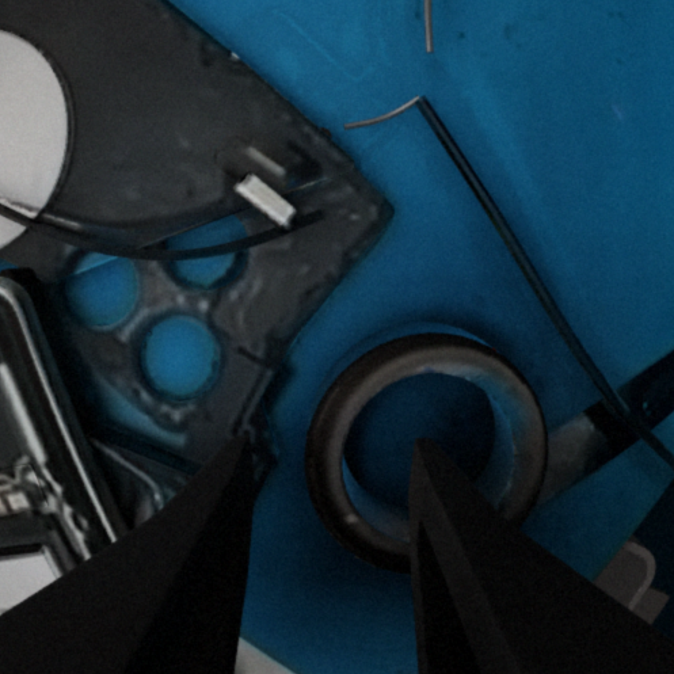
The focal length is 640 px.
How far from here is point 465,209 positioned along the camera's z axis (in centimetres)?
14.0

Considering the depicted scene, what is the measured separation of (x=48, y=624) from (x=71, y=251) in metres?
0.10

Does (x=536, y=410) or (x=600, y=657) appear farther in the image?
(x=536, y=410)

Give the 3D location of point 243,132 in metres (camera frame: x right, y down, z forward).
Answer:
(-0.020, -0.044, 0.132)

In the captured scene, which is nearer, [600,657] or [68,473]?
[600,657]

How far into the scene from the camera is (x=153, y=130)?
0.13 metres

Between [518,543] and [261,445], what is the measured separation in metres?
0.08

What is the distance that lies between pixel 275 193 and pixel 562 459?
9.2 cm

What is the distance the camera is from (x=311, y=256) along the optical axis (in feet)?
0.45

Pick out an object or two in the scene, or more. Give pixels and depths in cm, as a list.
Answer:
- tape roll [374, 528]: 12.9 cm

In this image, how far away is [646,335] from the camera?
14.4 cm

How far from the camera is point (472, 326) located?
14.4 centimetres

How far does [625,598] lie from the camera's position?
1.392 ft

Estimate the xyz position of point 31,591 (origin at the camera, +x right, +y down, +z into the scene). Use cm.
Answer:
(-6.9, 6.0, 12.9)

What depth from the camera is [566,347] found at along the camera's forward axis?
0.474 feet

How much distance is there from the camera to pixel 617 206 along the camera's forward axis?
5.51 inches

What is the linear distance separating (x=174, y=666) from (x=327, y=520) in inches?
1.86

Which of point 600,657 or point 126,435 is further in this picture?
point 126,435
